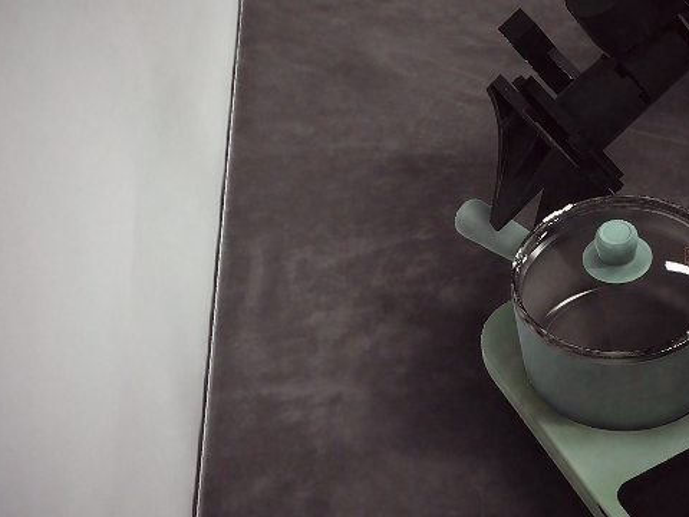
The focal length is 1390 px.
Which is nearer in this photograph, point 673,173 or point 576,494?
point 576,494

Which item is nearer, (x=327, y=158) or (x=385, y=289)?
(x=385, y=289)

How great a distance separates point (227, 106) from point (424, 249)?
31.3 centimetres

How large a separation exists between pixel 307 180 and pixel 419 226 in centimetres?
13.5

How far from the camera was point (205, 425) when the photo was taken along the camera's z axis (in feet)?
3.836

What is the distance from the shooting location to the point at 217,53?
1.440 m

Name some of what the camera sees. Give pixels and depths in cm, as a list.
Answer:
- mint green pot (579, 392): 100.4 cm
- clear pot lid (666, 254): 99.5 cm

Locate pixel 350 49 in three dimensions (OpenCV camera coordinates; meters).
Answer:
(0.007, -0.223, 1.486)

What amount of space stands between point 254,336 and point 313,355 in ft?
0.200

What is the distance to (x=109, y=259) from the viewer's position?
0.986 metres

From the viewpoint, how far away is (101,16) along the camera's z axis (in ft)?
3.405

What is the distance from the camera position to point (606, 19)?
102.6 cm

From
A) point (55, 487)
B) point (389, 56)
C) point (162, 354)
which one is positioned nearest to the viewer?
point (55, 487)

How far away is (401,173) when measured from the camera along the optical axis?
1.340 m

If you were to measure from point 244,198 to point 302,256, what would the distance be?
4.14 inches

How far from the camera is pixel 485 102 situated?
1388mm

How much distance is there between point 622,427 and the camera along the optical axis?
101.9cm

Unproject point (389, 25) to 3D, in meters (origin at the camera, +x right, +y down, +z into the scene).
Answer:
(0.049, -0.252, 1.503)
